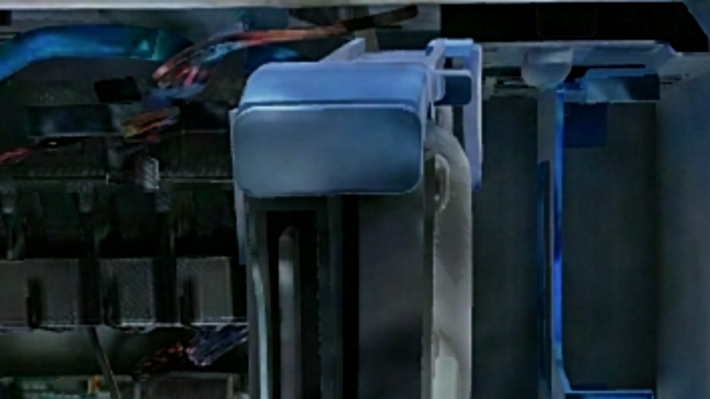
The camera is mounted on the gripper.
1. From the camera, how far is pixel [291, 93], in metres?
The distance between the lens and pixel [291, 93] is 0.119 metres.
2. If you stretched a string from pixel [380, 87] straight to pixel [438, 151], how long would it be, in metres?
The real-world distance between pixel [380, 87] and pixel [438, 151] is approximately 0.028 metres.
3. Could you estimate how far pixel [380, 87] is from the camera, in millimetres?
From the viewpoint of this photo, pixel [380, 87] is 120 millimetres away.
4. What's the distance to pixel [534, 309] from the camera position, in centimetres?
From where the picture was taken, pixel [534, 309] is about 44.4 centimetres away.
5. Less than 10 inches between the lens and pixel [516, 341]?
no
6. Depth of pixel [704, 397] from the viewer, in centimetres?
The distance from the camera to pixel [704, 397] is 34.2 centimetres.
